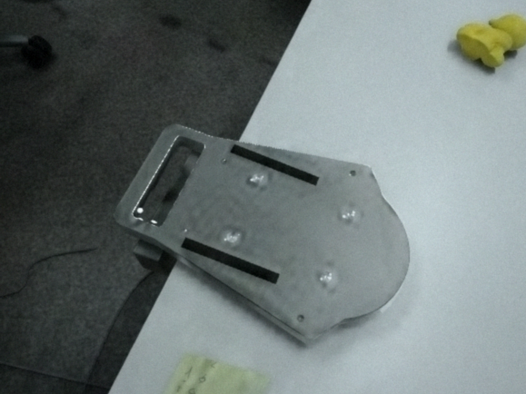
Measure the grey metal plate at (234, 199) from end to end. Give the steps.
Physical size: about 27.9 cm
Edge pixels: (142, 163), (401, 284)
Size in pixels = sqrt((401 - 142)^2 + (284 - 163)^2) = 286 px
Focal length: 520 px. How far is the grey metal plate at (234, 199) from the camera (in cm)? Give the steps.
Depth = focal length * physical size / size in pixels = 520 * 27.9 / 286 = 50.7 cm
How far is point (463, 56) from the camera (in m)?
0.660
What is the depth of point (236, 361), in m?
0.466
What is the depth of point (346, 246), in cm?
50.5
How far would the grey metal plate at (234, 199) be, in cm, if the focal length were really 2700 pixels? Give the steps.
Depth = focal length * physical size / size in pixels = 2700 * 27.9 / 286 = 263.4 cm
